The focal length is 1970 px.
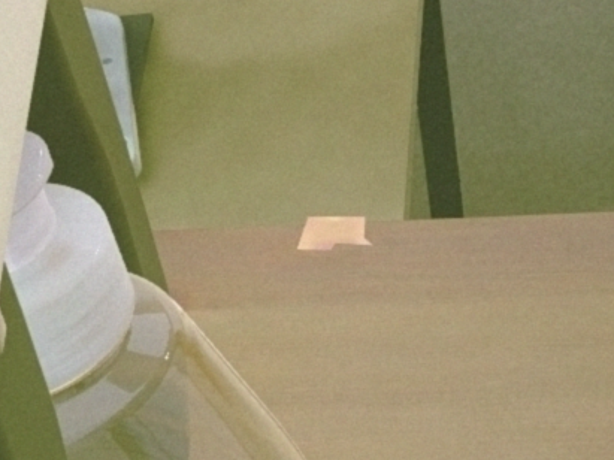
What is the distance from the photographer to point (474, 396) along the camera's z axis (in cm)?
58.7

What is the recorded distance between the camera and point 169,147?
99.4 centimetres

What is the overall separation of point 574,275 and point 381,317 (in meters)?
0.062

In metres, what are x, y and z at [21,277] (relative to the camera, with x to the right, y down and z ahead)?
(-0.034, 0.006, 0.236)

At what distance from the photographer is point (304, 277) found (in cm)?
64.3

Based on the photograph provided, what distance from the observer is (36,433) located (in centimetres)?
21.0

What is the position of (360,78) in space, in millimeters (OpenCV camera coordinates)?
(28, -78, 1014)

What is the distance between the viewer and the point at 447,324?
0.614m

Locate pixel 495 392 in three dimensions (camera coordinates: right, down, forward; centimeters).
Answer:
(5.6, 4.8, 58.7)

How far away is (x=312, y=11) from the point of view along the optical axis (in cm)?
106.9

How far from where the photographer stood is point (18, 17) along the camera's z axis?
0.211 m

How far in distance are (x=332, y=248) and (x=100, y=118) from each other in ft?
1.234

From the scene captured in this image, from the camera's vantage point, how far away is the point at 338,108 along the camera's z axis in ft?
3.272

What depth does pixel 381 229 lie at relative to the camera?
657 millimetres
